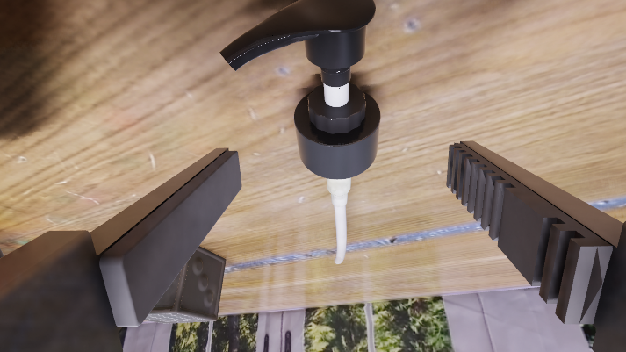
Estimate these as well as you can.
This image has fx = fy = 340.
The depth at the surface at 267,166 is 18 cm.
The surface at 617,168 sits 17 cm from the gripper's fingertips.
The distance from the fingertips to the surface at 125,91 is 9 cm.
